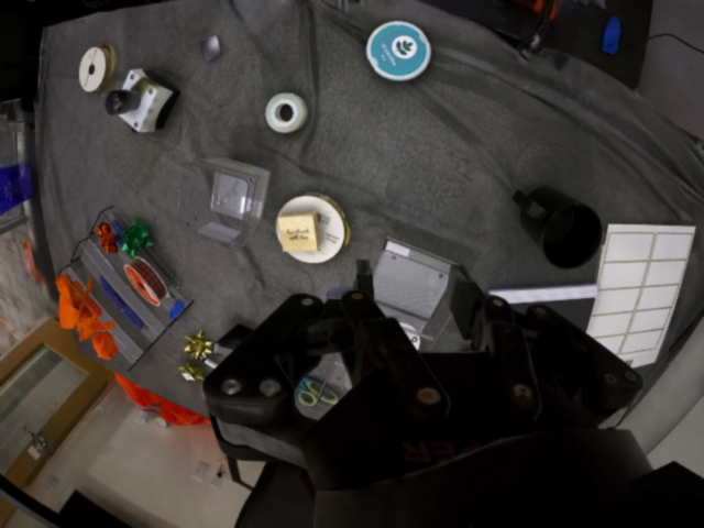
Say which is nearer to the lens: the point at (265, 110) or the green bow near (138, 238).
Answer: the point at (265, 110)
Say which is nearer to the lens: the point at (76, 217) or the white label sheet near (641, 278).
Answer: the white label sheet near (641, 278)
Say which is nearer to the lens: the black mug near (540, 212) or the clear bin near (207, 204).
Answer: the black mug
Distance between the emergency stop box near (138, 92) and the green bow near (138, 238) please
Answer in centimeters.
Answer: 25.1 cm
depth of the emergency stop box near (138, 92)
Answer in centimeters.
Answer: 36.8 cm
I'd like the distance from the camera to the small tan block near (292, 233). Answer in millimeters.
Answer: 441 mm
